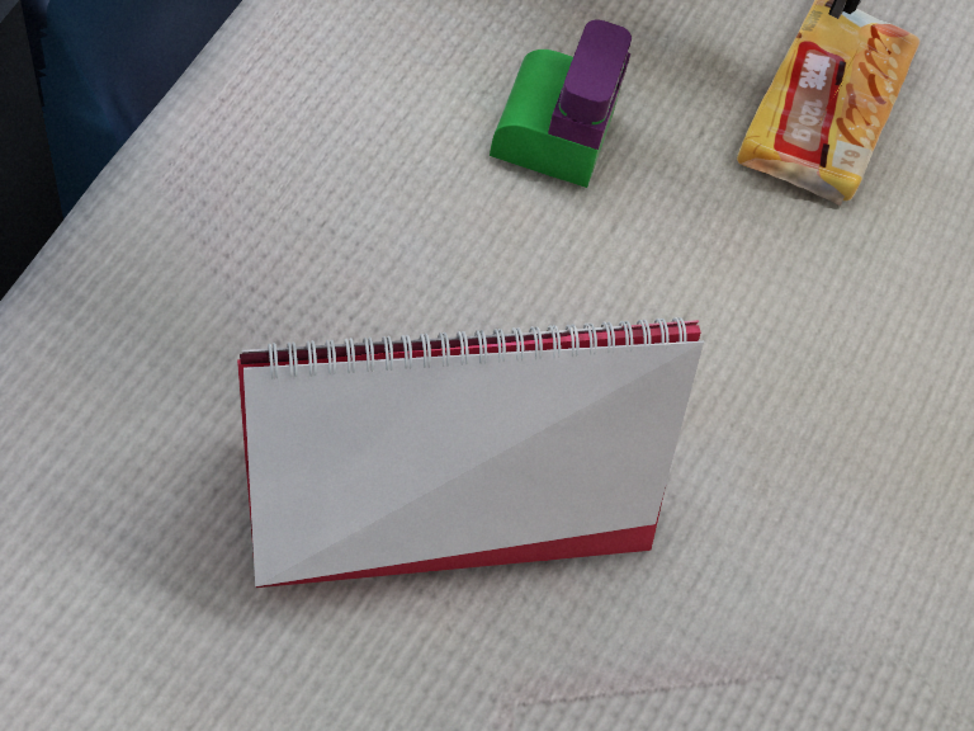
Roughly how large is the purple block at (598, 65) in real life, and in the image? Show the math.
Real size ≈ 7.2 cm
Opposite edges: (572, 141), (613, 24)
Size in pixels = √((613 − 572)² + (141 − 24)²) = 124 px
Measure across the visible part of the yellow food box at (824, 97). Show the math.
Real size ≈ 7.4 cm
Opposite edges: (774, 76), (884, 123)
Size in pixels = √((884 − 774)² + (123 − 76)²) = 120 px
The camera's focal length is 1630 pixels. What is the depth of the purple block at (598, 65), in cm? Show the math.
Depth = focal length × real size / size in pixels = 1630 × 7.2 / 124 = 94.6 cm
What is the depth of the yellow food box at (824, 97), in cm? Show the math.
Depth = focal length × real size / size in pixels = 1630 × 7.4 / 120 = 100.5 cm
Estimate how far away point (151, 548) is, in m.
0.842
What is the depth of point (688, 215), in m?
0.988
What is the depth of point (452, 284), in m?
0.944
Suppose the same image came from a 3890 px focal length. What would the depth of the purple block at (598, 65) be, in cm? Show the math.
Depth = focal length × real size / size in pixels = 3890 × 7.2 / 124 = 225.9 cm
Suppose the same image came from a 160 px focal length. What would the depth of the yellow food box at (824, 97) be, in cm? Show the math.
Depth = focal length × real size / size in pixels = 160 × 7.4 / 120 = 9.9 cm
